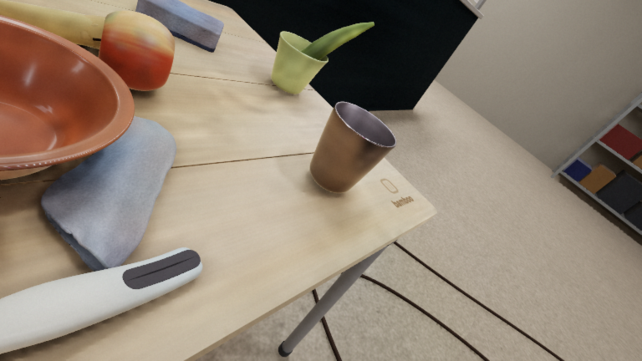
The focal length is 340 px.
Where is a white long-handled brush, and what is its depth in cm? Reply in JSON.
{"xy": [143, 280], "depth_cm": 19.4}
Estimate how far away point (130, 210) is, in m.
0.227
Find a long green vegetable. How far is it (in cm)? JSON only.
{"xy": [342, 37], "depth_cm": 50.9}
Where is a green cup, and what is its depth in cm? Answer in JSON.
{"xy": [288, 78], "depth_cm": 50.9}
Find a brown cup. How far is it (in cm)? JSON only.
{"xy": [343, 134], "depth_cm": 33.0}
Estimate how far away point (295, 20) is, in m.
1.192
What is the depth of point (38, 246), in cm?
19.2
